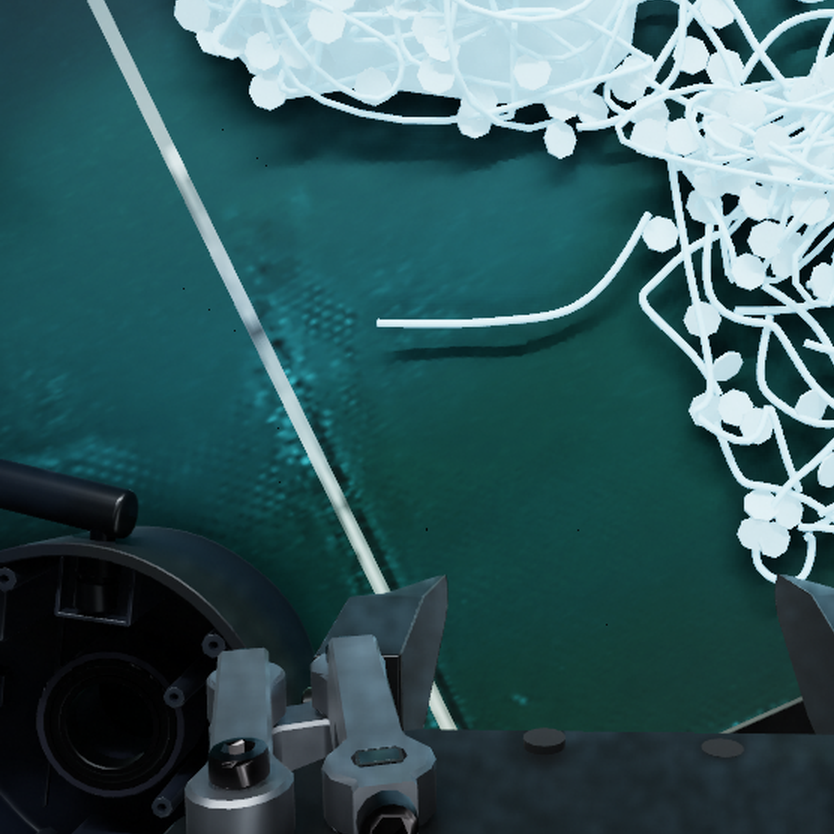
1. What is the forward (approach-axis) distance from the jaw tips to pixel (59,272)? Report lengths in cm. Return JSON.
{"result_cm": 14.8}
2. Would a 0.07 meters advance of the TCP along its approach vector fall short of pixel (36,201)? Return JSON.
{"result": true}
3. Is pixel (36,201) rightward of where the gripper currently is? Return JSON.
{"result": false}
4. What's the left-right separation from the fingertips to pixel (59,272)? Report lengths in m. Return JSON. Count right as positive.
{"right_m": -0.165}
